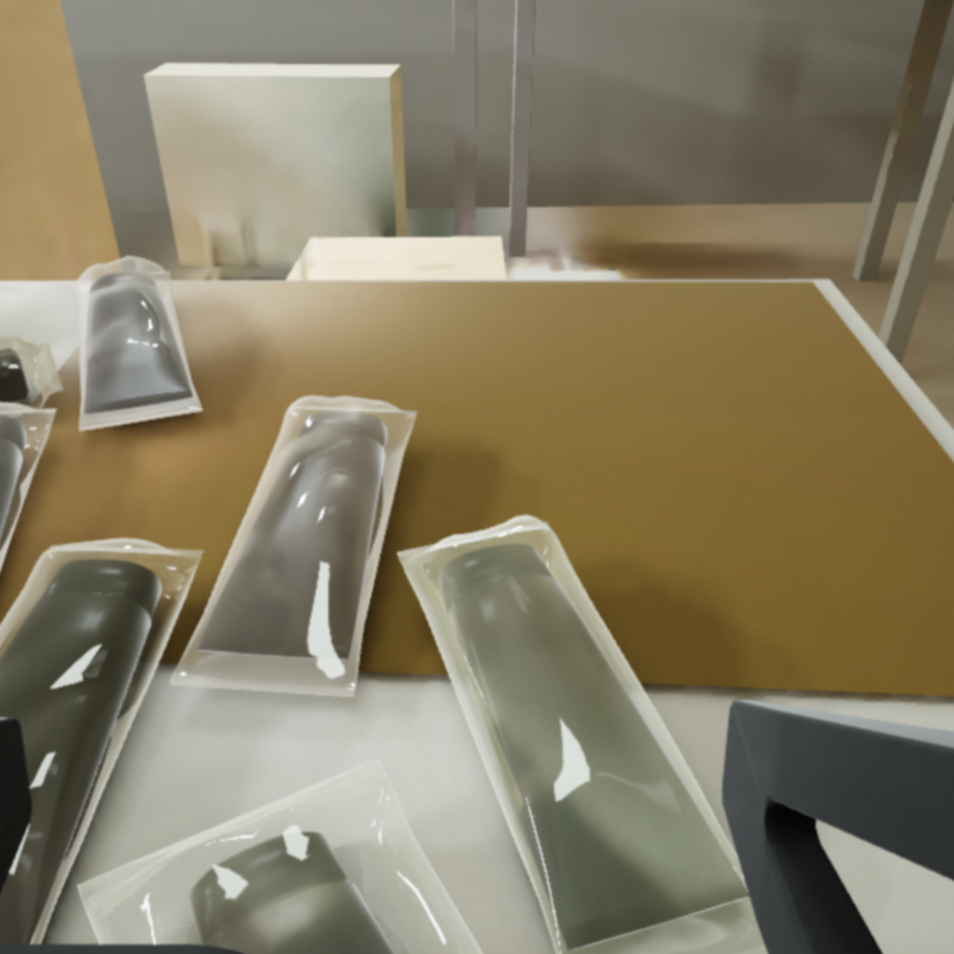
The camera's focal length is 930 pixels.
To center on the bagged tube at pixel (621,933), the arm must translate right.
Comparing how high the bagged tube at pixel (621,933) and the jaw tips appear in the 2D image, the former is lower.
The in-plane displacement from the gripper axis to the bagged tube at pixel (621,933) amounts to 0.053 m to the right and 0.095 m down.
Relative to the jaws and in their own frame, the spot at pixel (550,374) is 0.065 m to the right, 0.010 m up and 0.374 m forward.
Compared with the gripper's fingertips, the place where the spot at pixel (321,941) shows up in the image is lower.
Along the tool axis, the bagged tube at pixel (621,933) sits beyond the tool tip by 0.085 m.
